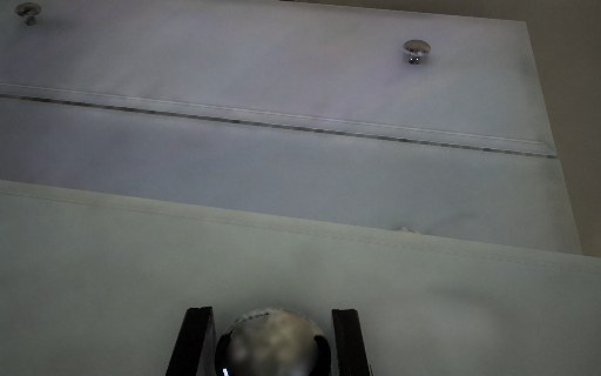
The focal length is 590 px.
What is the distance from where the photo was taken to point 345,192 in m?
0.504

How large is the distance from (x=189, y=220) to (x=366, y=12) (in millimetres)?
613

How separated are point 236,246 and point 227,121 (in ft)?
1.303

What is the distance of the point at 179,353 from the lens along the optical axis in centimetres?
14.2

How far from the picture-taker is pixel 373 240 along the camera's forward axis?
0.214m

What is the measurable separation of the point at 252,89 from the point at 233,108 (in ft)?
0.130

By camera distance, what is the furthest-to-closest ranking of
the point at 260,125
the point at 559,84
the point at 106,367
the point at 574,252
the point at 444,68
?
the point at 559,84, the point at 444,68, the point at 260,125, the point at 574,252, the point at 106,367

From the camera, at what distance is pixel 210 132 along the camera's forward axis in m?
0.568

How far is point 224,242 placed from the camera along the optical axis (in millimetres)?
211

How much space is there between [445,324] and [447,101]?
458mm

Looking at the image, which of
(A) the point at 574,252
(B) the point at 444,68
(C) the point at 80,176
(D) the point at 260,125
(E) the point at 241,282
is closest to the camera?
(E) the point at 241,282

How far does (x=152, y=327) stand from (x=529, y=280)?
4.91 inches

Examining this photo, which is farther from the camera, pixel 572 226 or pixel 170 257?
pixel 572 226

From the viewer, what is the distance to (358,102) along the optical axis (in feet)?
1.993

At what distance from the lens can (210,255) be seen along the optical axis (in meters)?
0.206

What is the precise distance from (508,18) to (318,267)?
0.791 m

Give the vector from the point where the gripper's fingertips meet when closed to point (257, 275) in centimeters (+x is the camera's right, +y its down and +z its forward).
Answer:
(-0.7, -1.1, 3.5)

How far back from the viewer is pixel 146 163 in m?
0.531

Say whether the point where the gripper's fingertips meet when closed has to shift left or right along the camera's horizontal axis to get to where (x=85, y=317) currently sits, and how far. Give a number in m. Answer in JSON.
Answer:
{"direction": "left", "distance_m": 0.060}

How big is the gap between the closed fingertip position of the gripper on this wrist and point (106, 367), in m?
0.052

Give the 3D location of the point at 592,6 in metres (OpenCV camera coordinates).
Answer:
(0.417, -0.259, 0.846)

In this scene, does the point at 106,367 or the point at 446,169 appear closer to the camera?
the point at 106,367

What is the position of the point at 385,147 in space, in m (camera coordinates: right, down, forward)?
(0.079, -0.038, 0.553)

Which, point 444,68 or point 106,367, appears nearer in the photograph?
point 106,367

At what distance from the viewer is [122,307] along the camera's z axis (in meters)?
0.189

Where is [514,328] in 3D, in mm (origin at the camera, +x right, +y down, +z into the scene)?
(67, 44, 184)
